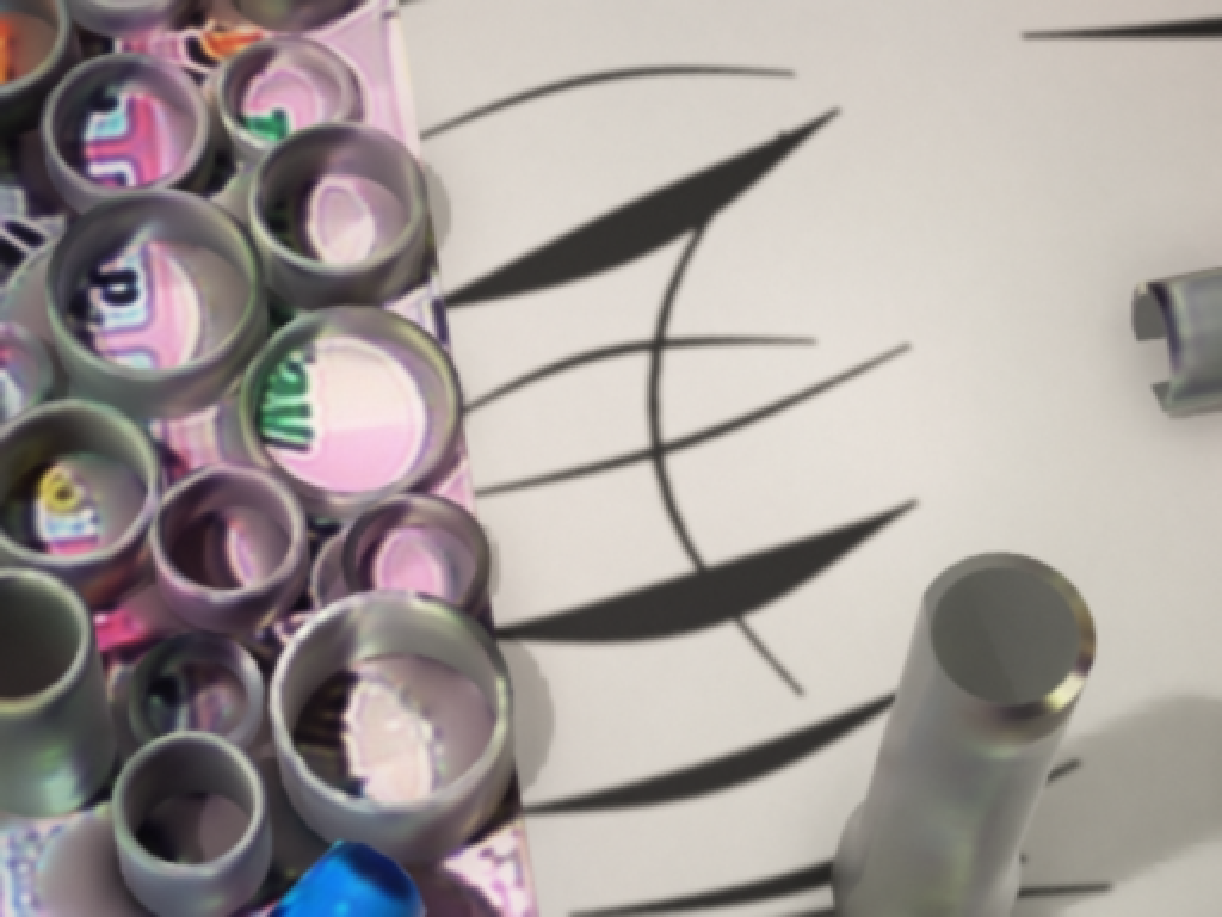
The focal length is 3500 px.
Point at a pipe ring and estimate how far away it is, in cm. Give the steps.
Position in the image: (218, 762)
Opposite edges: (114, 823), (269, 823)
Span in pixels = 269 - 114 = 155 px
True span ≈ 2.1 cm
Depth = focal length × true span / span in pixels = 3500 × 2.1 / 155 = 47.4 cm
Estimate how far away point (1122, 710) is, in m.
0.509
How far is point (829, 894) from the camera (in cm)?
49.5
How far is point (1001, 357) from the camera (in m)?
0.534
